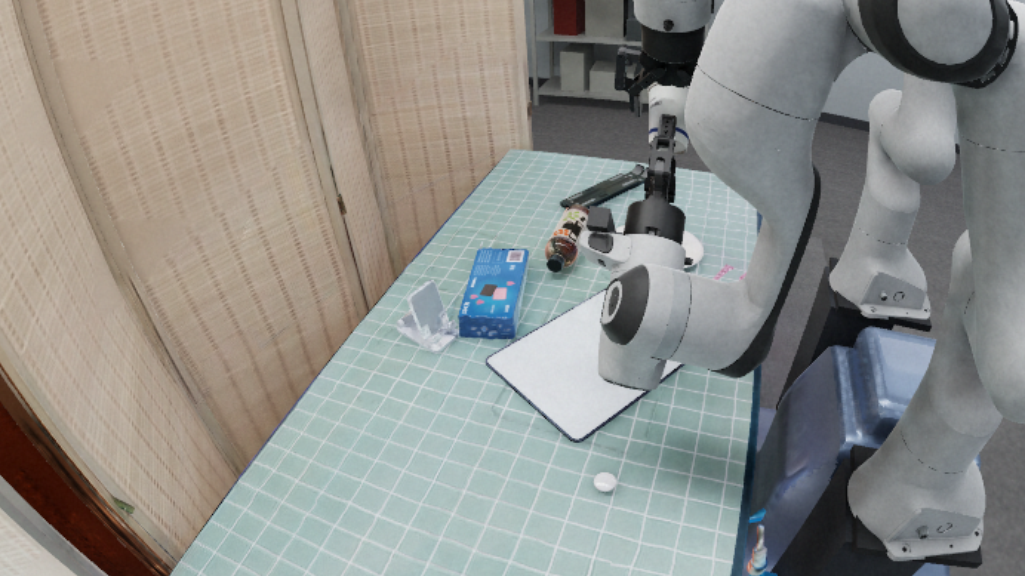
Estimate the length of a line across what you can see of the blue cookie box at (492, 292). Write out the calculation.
Actual size ≈ 9.8 cm
Edge pixels: (466, 288), (522, 298)
Size in the image = √((522 - 466)² + (298 - 288)²) = 57 px
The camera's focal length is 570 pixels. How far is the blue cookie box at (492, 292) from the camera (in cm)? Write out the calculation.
Distance from the camera = focal length · actual size / size in the image = 570 · 9.8 / 57 = 98.0 cm
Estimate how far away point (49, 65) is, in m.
0.58
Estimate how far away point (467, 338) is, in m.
0.94
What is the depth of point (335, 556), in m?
0.65
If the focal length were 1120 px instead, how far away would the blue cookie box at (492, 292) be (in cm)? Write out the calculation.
Distance from the camera = focal length · actual size / size in the image = 1120 · 9.8 / 57 = 192.6 cm
